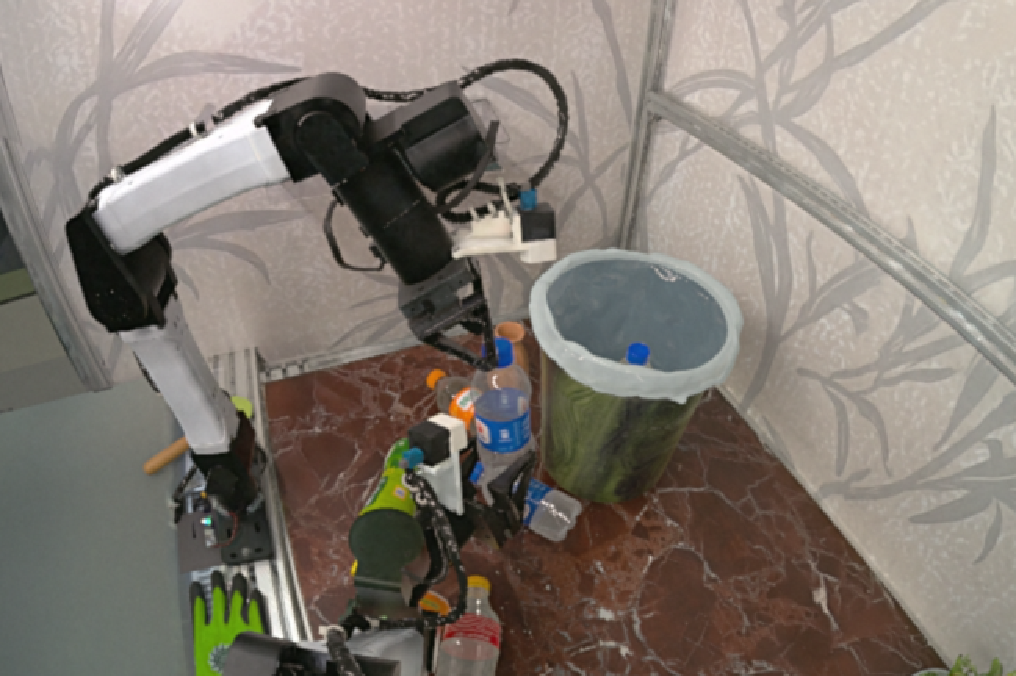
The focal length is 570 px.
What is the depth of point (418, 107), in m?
0.415
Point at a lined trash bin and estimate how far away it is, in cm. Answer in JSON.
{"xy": [592, 312], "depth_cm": 74.2}
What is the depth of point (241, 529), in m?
0.650
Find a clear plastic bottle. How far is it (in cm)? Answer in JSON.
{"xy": [495, 399], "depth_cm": 53.4}
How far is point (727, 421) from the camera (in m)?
0.861
